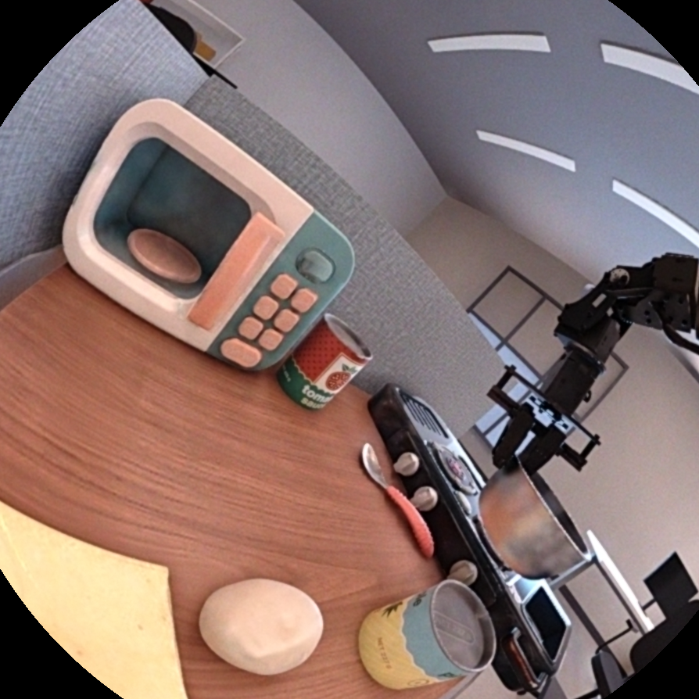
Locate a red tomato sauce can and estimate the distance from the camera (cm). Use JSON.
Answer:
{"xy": [310, 358], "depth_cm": 27.6}

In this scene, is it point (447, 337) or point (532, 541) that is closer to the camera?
point (532, 541)

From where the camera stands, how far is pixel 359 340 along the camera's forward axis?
32.5 centimetres

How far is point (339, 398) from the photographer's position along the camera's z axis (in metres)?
0.37

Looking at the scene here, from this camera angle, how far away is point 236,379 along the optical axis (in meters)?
0.25

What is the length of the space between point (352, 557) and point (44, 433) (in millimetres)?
206

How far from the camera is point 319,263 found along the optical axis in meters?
0.22

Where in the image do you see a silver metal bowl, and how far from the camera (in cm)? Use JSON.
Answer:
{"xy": [546, 531], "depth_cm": 12.6}

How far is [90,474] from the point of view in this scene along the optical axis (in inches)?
3.65

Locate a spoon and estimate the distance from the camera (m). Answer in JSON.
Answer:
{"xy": [371, 467], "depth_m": 0.289}

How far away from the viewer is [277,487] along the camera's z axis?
0.19 m

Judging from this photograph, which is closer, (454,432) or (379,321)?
(379,321)

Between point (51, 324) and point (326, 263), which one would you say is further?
point (326, 263)

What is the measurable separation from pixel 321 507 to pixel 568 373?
8.17 inches

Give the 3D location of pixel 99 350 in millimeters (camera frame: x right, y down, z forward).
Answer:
(-166, 1, 145)

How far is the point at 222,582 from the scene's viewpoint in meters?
0.10

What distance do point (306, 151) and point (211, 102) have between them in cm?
11.9

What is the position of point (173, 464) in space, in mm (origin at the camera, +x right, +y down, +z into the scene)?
(-101, 65, 139)

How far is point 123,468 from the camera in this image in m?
0.11

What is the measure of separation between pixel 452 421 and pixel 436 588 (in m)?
0.51
